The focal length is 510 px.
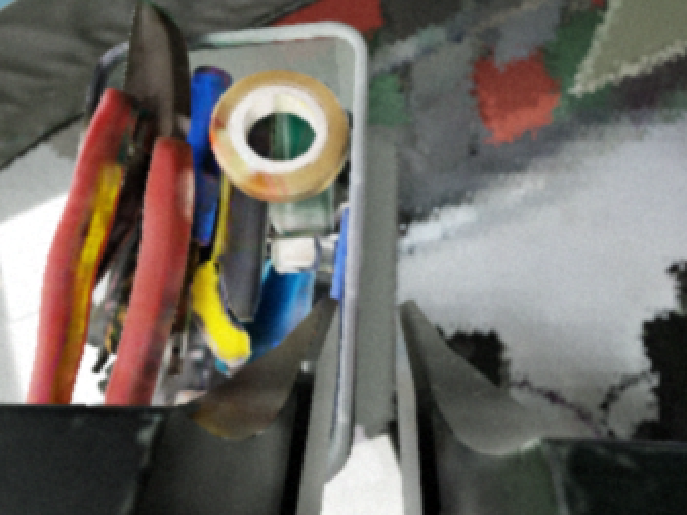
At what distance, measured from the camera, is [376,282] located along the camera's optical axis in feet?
0.721

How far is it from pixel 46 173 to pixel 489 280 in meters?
0.227

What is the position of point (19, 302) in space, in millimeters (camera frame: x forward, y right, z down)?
(258, -160, 22)

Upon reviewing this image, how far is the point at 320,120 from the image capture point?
0.189 meters

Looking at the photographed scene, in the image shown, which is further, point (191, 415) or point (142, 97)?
point (142, 97)

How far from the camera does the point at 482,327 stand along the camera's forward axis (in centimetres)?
20.7

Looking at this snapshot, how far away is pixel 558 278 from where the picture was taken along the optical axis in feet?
0.667

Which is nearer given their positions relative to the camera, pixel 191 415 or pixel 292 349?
pixel 191 415

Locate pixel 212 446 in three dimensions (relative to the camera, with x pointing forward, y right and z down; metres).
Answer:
(0.043, -0.011, 0.016)

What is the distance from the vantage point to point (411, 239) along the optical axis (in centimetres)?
22.0

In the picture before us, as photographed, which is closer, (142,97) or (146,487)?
(146,487)

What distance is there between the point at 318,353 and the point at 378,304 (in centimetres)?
12.3

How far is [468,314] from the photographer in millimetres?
209

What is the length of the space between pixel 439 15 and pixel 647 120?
0.101m

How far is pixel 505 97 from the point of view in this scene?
0.728 feet

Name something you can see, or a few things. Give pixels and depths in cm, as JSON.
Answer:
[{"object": "beige tape roll", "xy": [240, 159], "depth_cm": 18.4}]

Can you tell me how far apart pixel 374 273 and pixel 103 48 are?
0.188 m

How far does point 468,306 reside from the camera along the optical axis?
209mm
